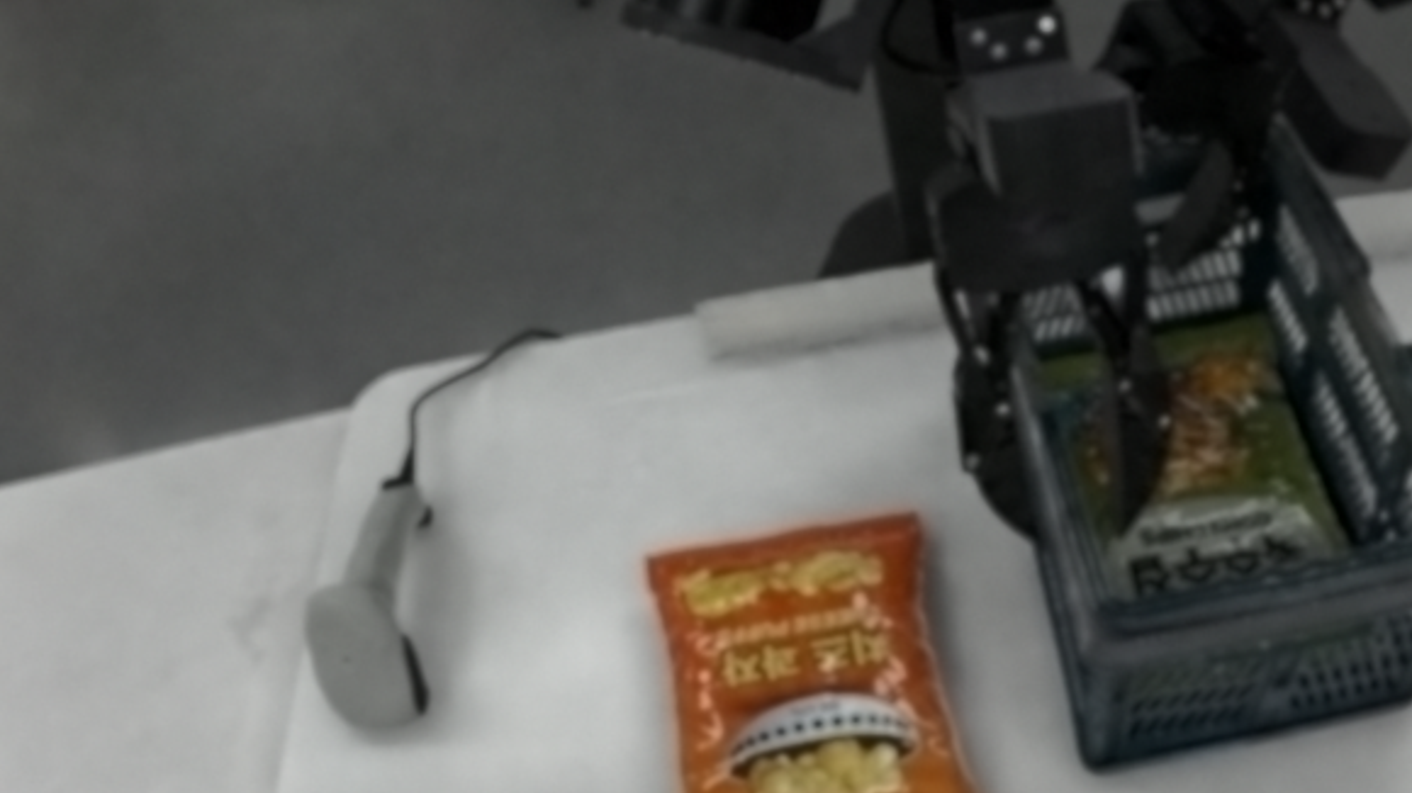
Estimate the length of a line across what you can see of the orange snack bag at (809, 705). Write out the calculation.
Actual size ≈ 14.3 cm
Edge pixels: (674, 724), (939, 687)
Size in pixels = √((939 - 674)² + (724 - 687)²) = 268 px
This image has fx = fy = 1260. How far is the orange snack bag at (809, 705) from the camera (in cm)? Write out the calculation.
Depth = focal length · actual size / size in pixels = 1260 · 14.3 / 268 = 67.2 cm
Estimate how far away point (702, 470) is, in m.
0.825
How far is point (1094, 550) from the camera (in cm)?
52.6
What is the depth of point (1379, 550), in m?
0.475
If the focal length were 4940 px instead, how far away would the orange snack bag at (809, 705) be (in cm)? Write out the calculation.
Depth = focal length · actual size / size in pixels = 4940 · 14.3 / 268 = 263.6 cm
